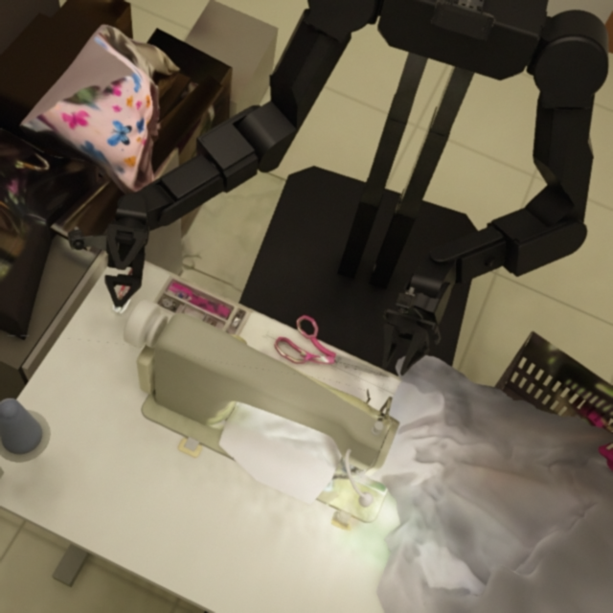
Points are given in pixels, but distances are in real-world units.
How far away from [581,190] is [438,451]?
56.4 cm

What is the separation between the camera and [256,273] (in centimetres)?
232.5

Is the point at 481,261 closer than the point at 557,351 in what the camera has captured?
Yes

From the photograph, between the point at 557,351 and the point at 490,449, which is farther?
the point at 557,351

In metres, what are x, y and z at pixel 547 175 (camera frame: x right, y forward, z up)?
(0.459, 1.593, 0.249)

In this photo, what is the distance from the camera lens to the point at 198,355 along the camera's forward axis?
1.382 m

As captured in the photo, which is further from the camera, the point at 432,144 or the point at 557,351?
the point at 557,351

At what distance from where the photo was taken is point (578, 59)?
4.481 feet

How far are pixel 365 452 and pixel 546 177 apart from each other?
657 millimetres

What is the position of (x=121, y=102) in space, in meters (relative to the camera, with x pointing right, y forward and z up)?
(-0.408, 1.837, 0.450)

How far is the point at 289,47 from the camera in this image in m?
1.507

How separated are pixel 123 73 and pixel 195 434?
0.850 m

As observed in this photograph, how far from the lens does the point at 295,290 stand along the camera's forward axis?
2.314 metres

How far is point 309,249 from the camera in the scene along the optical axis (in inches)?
93.86

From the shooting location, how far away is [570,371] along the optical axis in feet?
7.591

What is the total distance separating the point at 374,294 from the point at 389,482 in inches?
34.28

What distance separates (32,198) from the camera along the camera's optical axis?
186.4cm
